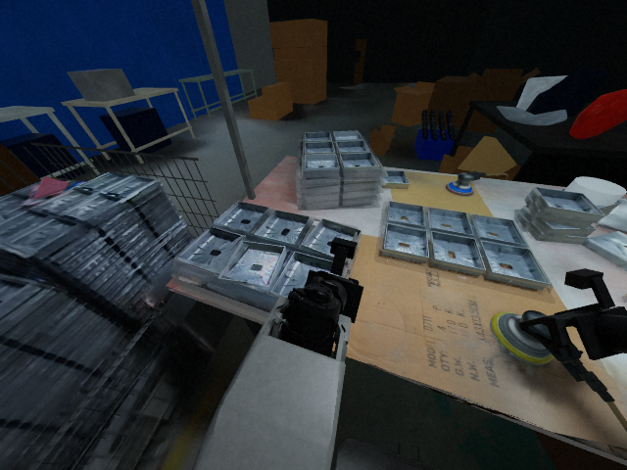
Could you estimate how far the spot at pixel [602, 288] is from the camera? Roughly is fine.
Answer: In this image, the depth of the spot at pixel [602, 288] is roughly 13 inches.
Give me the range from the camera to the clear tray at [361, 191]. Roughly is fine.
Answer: As far as I can tell, the clear tray at [361, 191] is 32 inches from the camera.
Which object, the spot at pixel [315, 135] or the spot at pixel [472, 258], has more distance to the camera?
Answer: Between the spot at pixel [472, 258] and the spot at pixel [315, 135], the one that lies farther from the camera is the spot at pixel [315, 135].
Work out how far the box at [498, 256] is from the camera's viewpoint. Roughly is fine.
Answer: The camera depth at the box at [498, 256] is 25 inches.
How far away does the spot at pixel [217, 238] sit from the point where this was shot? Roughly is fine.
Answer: Relative to the camera, the spot at pixel [217, 238] sits at a depth of 24 inches.
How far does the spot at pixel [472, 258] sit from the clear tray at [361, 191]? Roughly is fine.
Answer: The Euclidean distance from the clear tray at [361, 191] to the spot at pixel [472, 258] measures 17 inches.
